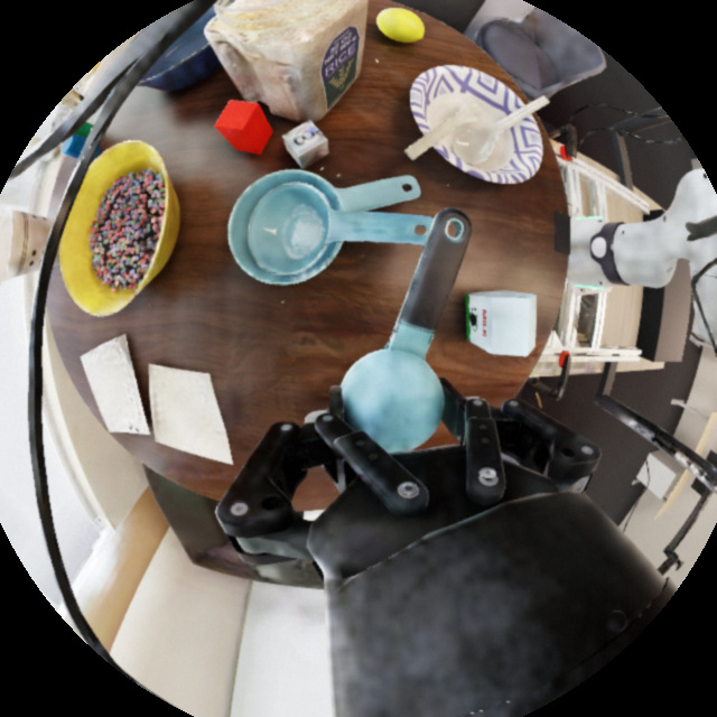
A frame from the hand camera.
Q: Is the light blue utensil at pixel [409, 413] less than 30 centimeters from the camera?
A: Yes
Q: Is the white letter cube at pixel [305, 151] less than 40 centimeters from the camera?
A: Yes
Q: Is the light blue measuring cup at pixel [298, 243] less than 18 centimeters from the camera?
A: No
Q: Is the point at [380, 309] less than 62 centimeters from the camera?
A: Yes
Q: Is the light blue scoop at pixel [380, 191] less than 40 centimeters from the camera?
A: Yes
